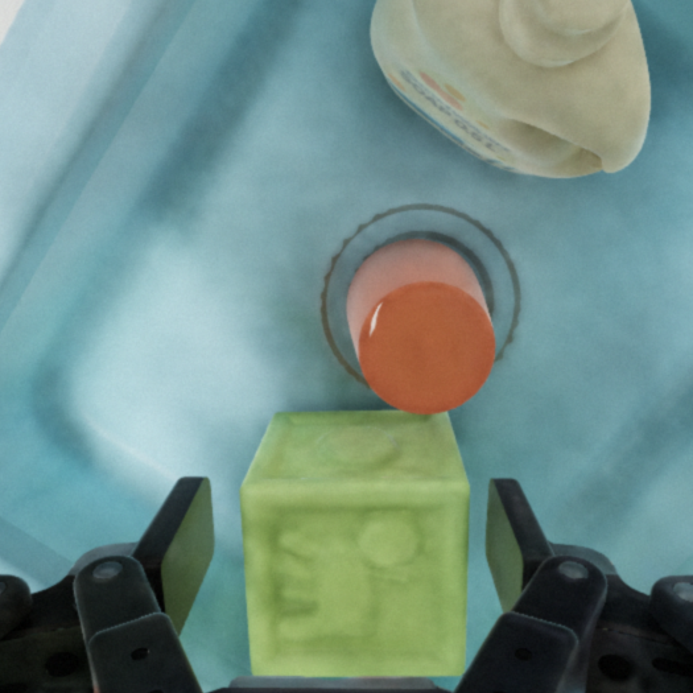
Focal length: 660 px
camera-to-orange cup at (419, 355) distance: 0.146 metres
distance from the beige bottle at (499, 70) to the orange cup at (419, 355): 0.061 metres
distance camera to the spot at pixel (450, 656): 0.161 metres
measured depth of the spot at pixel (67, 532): 0.175 metres
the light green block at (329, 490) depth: 0.152 metres
